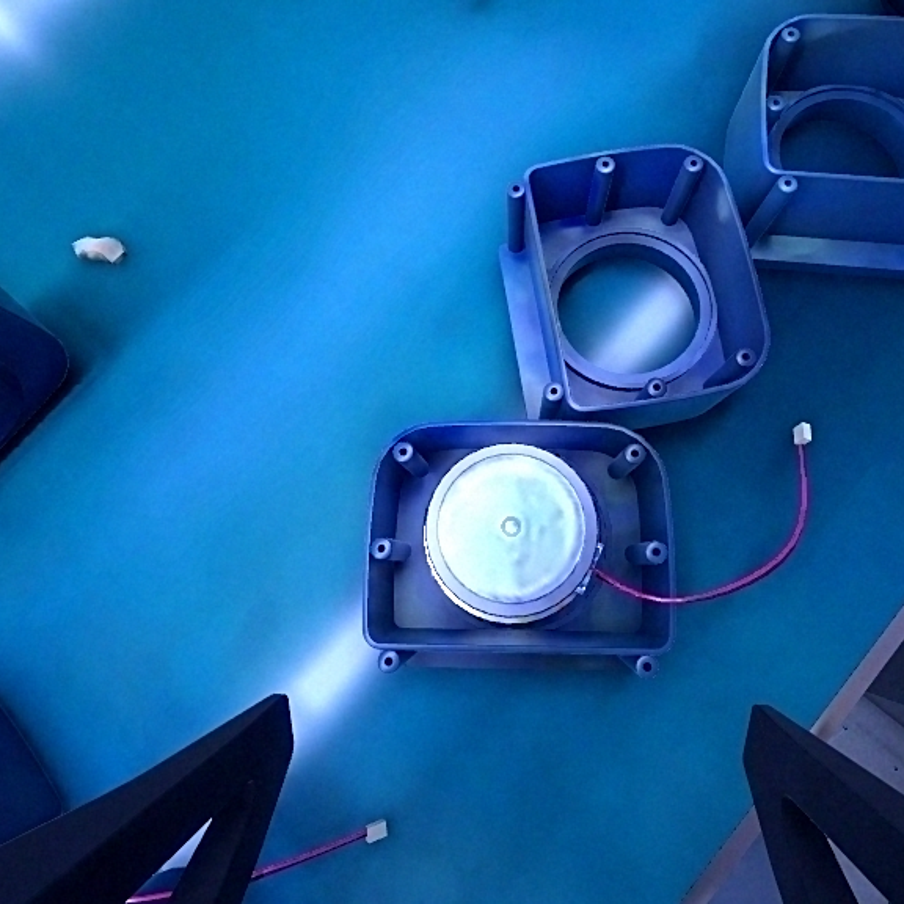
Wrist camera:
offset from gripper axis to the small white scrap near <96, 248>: Left: 156 millimeters, then up: 93 millimeters.
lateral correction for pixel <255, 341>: Left.
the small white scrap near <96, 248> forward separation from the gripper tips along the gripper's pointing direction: 118 millimeters.
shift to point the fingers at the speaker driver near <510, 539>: Left: 2 millimeters, then up: 20 millimeters.
